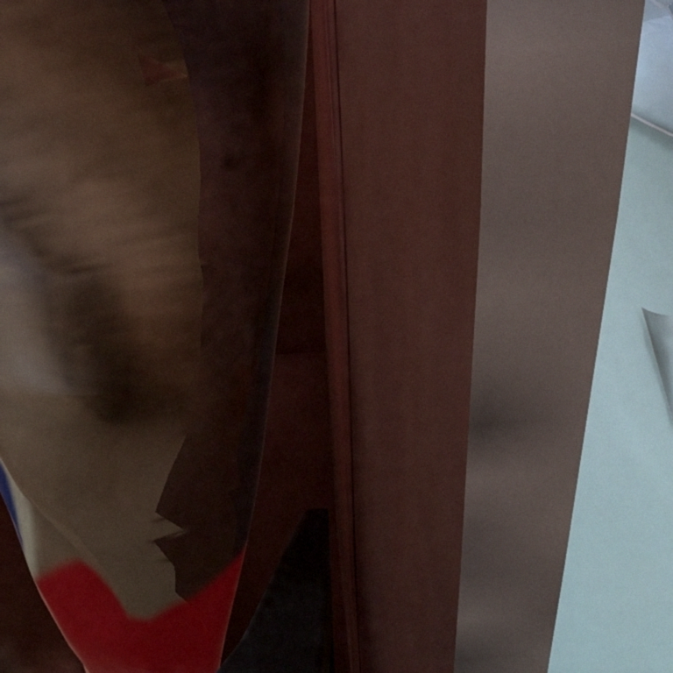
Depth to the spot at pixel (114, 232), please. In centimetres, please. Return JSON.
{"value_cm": 8.7}

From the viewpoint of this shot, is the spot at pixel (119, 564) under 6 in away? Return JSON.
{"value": true}

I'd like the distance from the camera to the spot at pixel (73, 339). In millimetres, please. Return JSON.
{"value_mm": 91}

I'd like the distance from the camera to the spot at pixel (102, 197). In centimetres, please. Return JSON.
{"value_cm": 8.4}

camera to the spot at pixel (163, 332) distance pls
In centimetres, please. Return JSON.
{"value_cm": 9.3}

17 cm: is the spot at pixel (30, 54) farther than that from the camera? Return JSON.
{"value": false}

